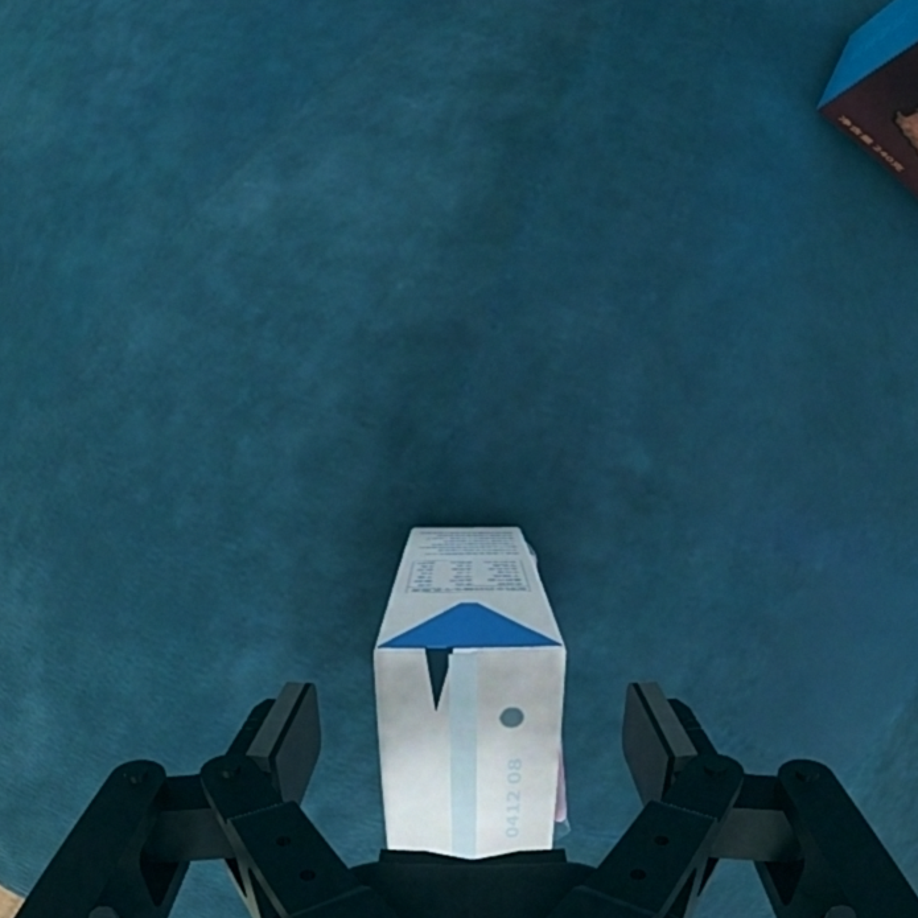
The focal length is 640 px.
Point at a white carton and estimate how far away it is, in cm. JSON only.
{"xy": [441, 748], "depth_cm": 13.0}
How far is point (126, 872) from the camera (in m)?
0.08
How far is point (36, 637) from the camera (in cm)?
23.7
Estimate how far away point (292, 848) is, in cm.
8.3
